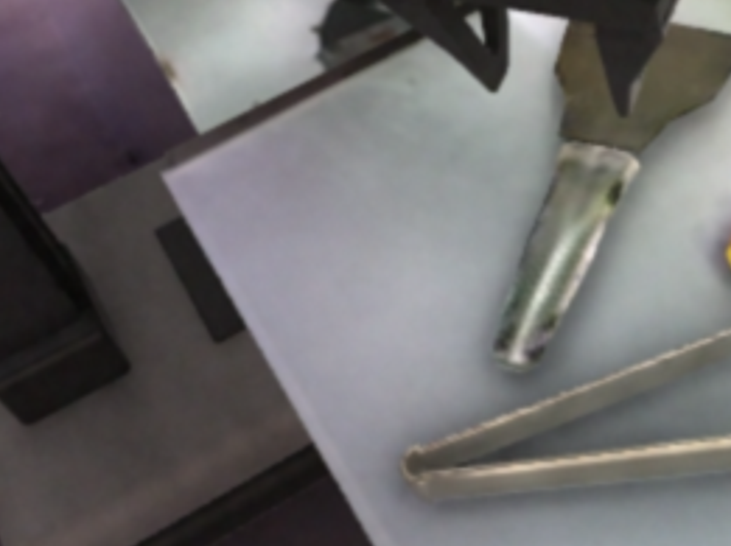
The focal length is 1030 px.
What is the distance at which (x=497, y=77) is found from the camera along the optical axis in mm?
389

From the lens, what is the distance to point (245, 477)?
115.3cm

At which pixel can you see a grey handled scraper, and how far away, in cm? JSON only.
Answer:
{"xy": [547, 267], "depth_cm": 42.4}

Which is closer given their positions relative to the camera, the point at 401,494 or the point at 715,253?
the point at 401,494

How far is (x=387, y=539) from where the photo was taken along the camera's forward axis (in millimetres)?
383

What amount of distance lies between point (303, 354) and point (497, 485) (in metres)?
0.109

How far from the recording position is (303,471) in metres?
1.193

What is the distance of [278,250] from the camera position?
1.560ft

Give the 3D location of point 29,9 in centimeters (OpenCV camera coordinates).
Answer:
(-60.8, -48.2, 198.0)

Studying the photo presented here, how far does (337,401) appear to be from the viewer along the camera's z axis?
42.2 centimetres

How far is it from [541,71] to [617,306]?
147 millimetres

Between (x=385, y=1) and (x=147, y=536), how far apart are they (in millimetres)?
922

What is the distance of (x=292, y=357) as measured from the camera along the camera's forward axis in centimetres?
44.0

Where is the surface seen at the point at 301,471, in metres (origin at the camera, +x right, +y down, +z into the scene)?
(-0.071, 0.226, 1.191)

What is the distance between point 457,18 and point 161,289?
0.957 metres

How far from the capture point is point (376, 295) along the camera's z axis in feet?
1.476

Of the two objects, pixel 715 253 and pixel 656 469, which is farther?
pixel 715 253
